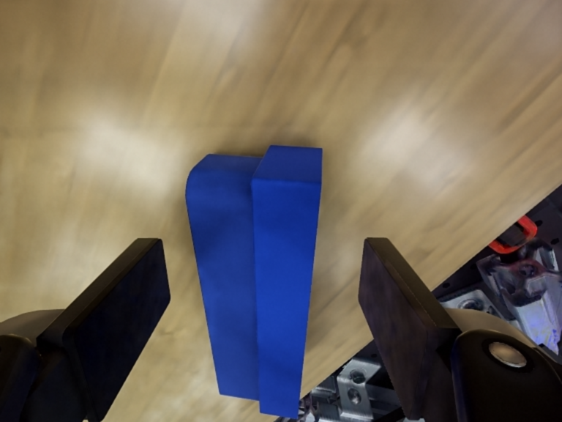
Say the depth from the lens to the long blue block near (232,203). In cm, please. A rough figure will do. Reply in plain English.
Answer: Roughly 8 centimetres.
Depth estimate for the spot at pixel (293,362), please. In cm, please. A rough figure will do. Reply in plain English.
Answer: The depth is 11 centimetres.
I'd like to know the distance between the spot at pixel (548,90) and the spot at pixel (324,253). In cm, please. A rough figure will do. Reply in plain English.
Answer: That's roughly 10 centimetres.
